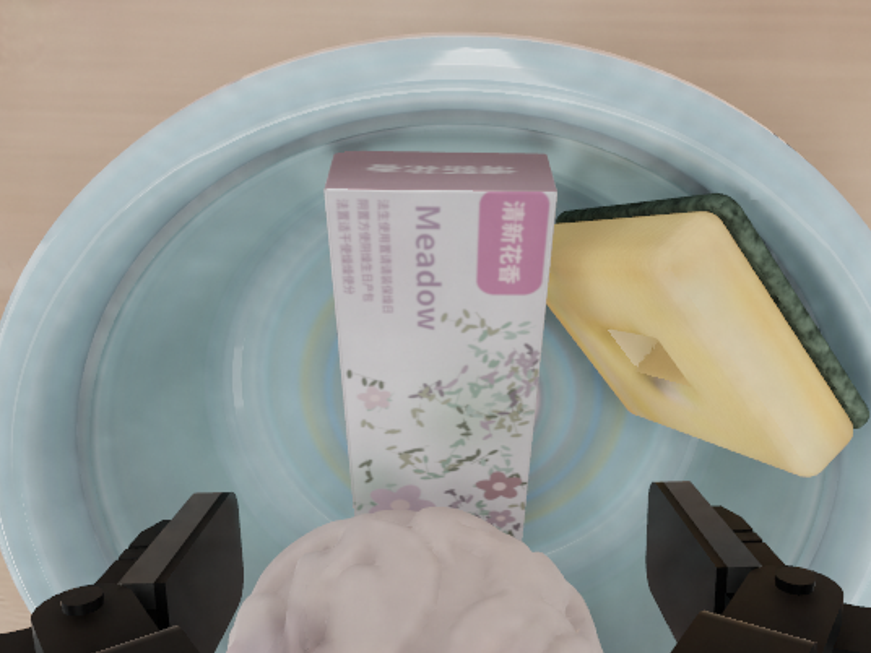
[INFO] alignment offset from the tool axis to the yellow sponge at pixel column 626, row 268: right: 1.6 inches and up: 1.9 inches
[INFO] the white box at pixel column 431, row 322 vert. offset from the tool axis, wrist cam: up: 1.3 inches
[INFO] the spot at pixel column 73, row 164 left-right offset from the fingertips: left: 4.4 inches
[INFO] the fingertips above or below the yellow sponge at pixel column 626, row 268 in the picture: below
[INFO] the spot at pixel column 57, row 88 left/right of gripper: left
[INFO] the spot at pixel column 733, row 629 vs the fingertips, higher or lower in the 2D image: lower
